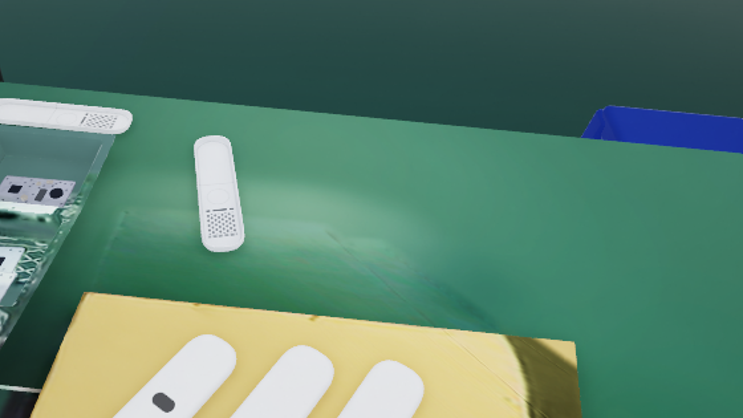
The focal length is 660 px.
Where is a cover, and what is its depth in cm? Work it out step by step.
Position in the image: (207, 360)
Edge pixels: (154, 375), (193, 415)
Size in the image = √((193 - 154)² + (415 - 375)²) = 56 px
Physical size ≈ 3.8 cm
Distance = focal length × physical size / size in the image = 660 × 3.8 / 56 = 44.8 cm
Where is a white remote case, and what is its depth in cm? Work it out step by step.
Position in the image: (214, 207)
Edge pixels: (197, 196), (238, 191)
Size in the image = √((238 - 197)² + (196 - 191)²) = 41 px
Physical size ≈ 3.8 cm
Distance = focal length × physical size / size in the image = 660 × 3.8 / 41 = 61.2 cm
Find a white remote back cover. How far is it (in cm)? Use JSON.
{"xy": [293, 385], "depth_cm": 44.0}
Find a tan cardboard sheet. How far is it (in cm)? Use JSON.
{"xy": [121, 327], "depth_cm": 47.4}
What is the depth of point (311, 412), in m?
0.431
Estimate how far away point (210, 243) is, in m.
0.565
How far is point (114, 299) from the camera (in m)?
0.493
